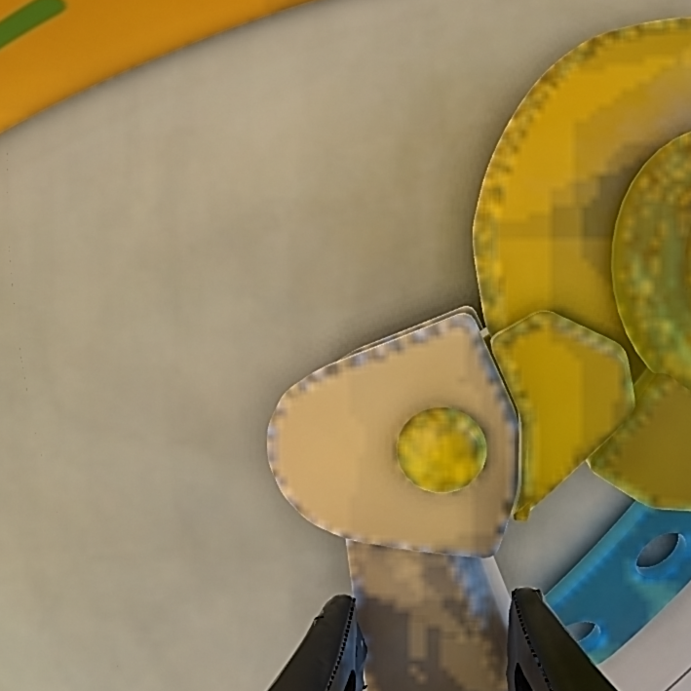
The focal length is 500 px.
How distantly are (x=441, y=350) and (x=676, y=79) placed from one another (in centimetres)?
6.2

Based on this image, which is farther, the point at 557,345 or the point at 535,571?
the point at 535,571

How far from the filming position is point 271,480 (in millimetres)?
126

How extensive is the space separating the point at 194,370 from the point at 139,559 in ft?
0.230

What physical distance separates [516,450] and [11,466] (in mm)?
158

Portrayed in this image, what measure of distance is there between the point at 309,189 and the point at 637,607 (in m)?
0.144

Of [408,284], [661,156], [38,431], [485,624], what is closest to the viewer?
[661,156]

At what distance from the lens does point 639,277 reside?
0.210 ft

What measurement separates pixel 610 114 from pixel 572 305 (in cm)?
3.2

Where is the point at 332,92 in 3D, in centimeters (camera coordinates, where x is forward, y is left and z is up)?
(10.3, 0.3, 5.7)

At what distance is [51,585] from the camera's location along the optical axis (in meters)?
0.153

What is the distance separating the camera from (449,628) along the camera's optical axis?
0.277 feet

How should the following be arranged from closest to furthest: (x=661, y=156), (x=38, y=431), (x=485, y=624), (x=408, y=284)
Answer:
(x=661, y=156), (x=485, y=624), (x=408, y=284), (x=38, y=431)

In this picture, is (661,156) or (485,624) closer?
(661,156)

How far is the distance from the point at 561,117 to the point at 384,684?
0.112 metres

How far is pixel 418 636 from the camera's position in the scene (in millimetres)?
86

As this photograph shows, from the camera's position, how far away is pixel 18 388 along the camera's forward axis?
135 millimetres

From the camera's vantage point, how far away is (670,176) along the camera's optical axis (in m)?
0.060

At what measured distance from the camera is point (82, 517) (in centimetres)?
14.1

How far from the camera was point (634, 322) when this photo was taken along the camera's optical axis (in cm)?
6.6

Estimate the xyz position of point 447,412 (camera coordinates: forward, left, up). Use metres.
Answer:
(0.075, -0.015, -0.010)

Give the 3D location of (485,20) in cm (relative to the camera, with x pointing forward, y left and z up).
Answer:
(9.4, -3.2, 7.4)

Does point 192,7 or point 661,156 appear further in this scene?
point 192,7
